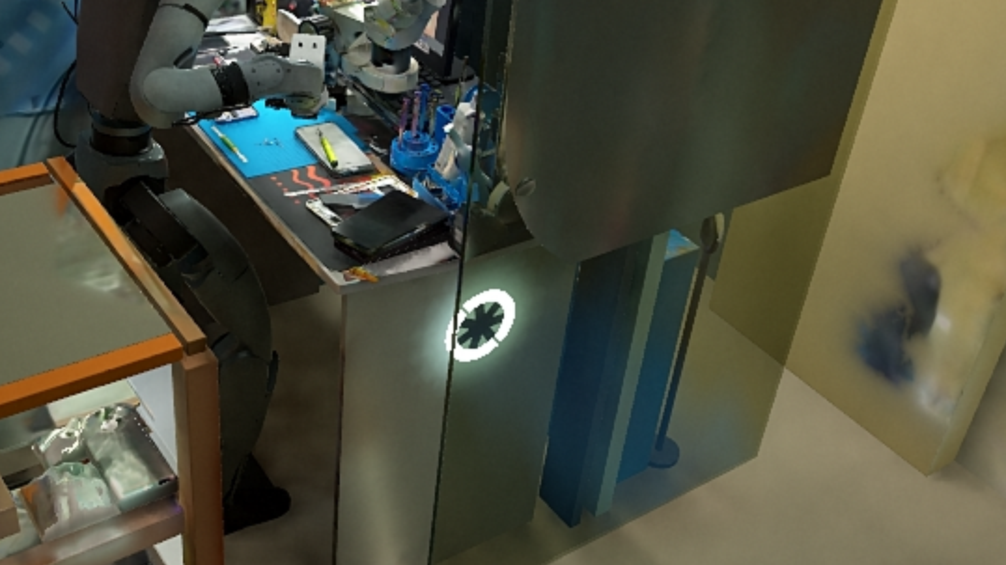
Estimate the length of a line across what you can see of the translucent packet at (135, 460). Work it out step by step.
True size ≈ 7.6 cm
Edges: (102, 480), (158, 448)
Size in the image = sqrt((158 - 102)^2 + (480 - 448)^2) = 64 px
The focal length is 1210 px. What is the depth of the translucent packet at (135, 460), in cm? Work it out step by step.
Distance = focal length * true size / size in the image = 1210 * 7.6 / 64 = 143.7 cm
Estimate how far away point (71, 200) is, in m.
1.544
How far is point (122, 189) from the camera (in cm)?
182.4
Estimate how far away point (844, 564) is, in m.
2.325
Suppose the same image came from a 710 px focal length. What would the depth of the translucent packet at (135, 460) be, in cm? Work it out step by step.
Distance = focal length * true size / size in the image = 710 * 7.6 / 64 = 84.3 cm
